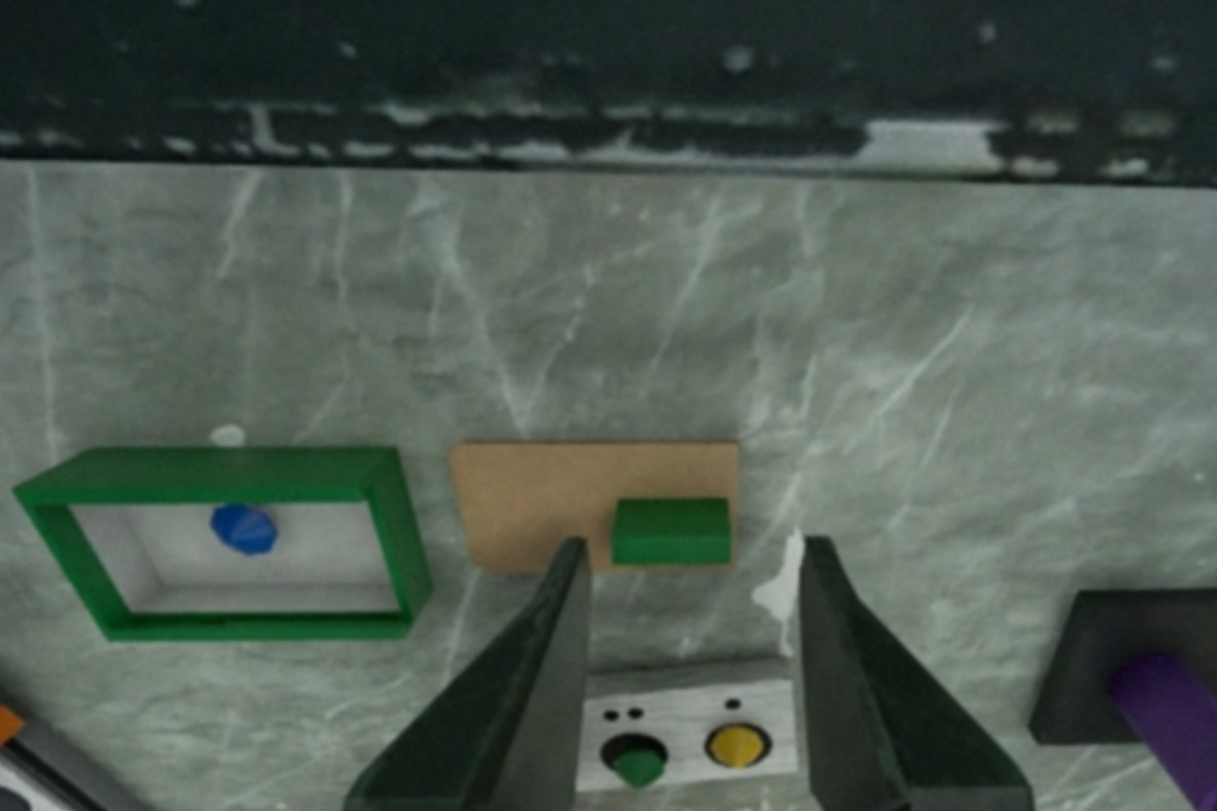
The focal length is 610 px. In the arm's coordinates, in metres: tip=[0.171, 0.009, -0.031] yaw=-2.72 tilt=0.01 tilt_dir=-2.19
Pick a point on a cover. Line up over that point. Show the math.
Cover: at (691, 479)
Spot straight below the gripper: (694, 562)
Offset right in the image ~ -0.001 m
Offset up in the image ~ 0.016 m
Image right, in the arm's axes = (cos(yaw), sin(yaw)) = (cos(-2.72), sin(-2.72)) = (-0.912, -0.409)
Image up, in the arm's axes = (-sin(yaw), cos(yaw)) = (0.409, -0.912)
Move = offset right * image right + offset up * image up = -0.001 * (-0.912, -0.409) + 0.016 * (0.409, -0.912) = (0.007, -0.014) m
New position = tip + move = (0.171, 0.009) + (0.007, -0.014) = (0.178, -0.005) m
Length of the move = sqrt(0.007**2 + (-0.014)**2) = 0.016 m
Lined up before moving (within 0.02 m)? 0.016 < 0.02, so yes
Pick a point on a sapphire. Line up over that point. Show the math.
Sapphire: at (239, 528)
Spot straight below the gripper: (694, 562)
Offset right in the image ~ -0.135 m
Offset up in the image ~ 0.005 m
Image right, in the arm's axes = (cos(yaw), sin(yaw)) = (cos(-2.72), sin(-2.72)) = (-0.912, -0.409)
Image up, in the arm's axes = (-sin(yaw), cos(yaw)) = (0.409, -0.912)
Move = offset right * image right + offset up * image up = -0.135 * (-0.912, -0.409) + 0.005 * (0.409, -0.912) = (0.125, 0.051) m
New position = tip + move = (0.171, 0.009) + (0.125, 0.051) = (0.296, 0.060) m
Length of the move = sqrt(0.125**2 + 0.051**2) = 0.135 m
Lined up before moving (within 0.02 m)? 0.135 >= 0.02, so no
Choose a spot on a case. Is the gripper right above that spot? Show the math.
Case: at (326, 528)
Spot straight below the gripper: (694, 562)
Offset right in the image ~ -0.116 m
Offset up in the image ~ -0.002 m
Image right, in the arm's axes = (cos(yaw), sin(yaw)) = (cos(-2.72), sin(-2.72)) = (-0.912, -0.409)
Image up, in the arm's axes = (-sin(yaw), cos(yaw)) = (0.409, -0.912)
Move = offset right * image right + offset up * image up = -0.116 * (-0.912, -0.409) + (-0.002) * (0.409, -0.912) = (0.105, 0.049) m
New position = tip + move = (0.171, 0.009) + (0.105, 0.049) = (0.276, 0.058) m
Length of the move = sqrt(0.105**2 + 0.049**2) = 0.116 m
Lined up (within 0.02 m)? 0.116 >= 0.02, so no
